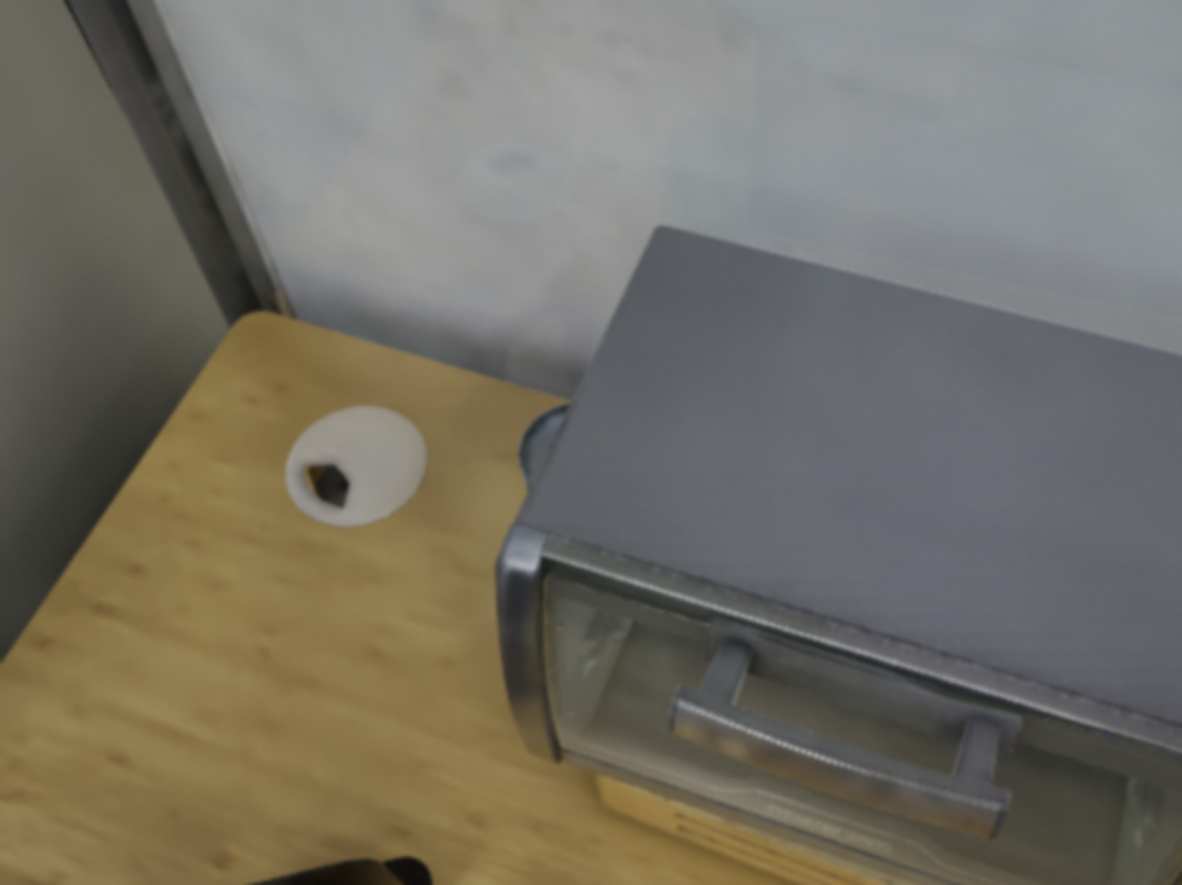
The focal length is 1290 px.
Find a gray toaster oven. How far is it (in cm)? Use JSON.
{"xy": [701, 597], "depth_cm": 53.1}
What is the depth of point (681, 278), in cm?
61.8
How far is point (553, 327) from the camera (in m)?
0.90
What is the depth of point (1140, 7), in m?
0.56
